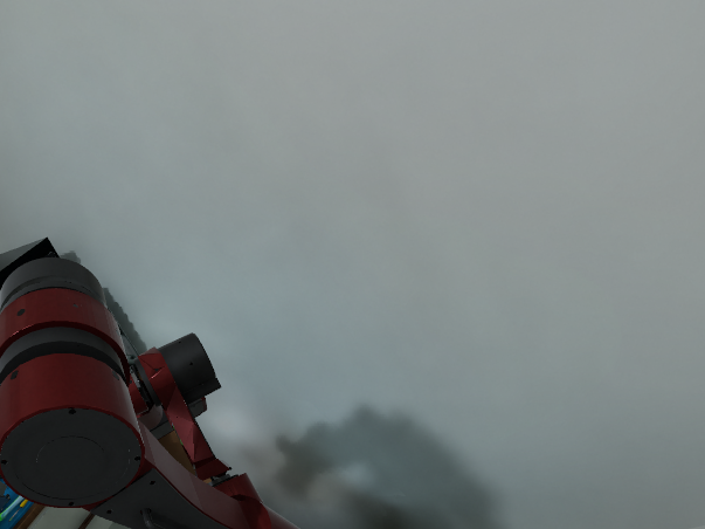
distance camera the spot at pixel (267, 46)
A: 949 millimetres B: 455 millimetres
A: 949 millimetres
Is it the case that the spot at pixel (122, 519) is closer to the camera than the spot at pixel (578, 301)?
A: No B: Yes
B: Yes
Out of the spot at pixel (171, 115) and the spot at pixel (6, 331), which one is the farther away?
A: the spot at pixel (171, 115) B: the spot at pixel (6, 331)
A: the spot at pixel (171, 115)
